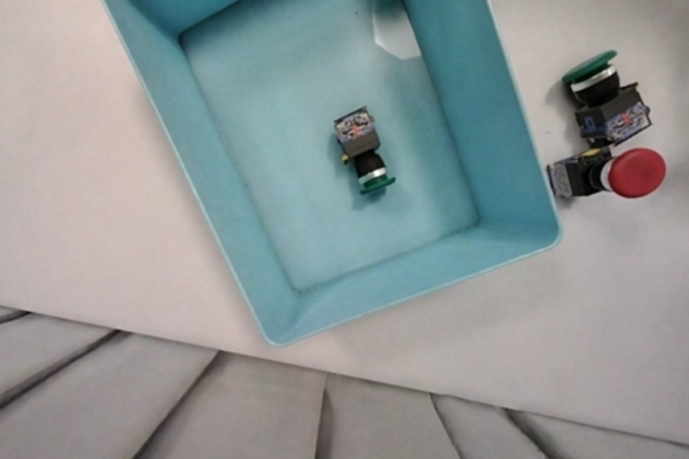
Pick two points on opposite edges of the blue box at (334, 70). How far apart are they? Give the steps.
Physical size ≈ 24.6 cm
Opposite edges: (164, 132), (494, 12)
Size in pixels = √((494 - 164)² + (132 - 12)²) = 351 px
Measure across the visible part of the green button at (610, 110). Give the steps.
Physical size ≈ 8.0 cm
Opposite edges: (586, 59), (624, 141)
Size in pixels = √((624 - 586)² + (141 - 59)²) = 90 px
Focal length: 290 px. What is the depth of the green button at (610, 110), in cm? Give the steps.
Distance from the camera = focal length · physical size / size in pixels = 290 · 8.0 / 90 = 25.8 cm
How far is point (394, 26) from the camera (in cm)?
28.1
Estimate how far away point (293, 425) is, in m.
0.26
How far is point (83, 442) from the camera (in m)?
0.21
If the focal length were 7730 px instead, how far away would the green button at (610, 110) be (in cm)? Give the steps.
Distance from the camera = focal length · physical size / size in pixels = 7730 · 8.0 / 90 = 687.1 cm
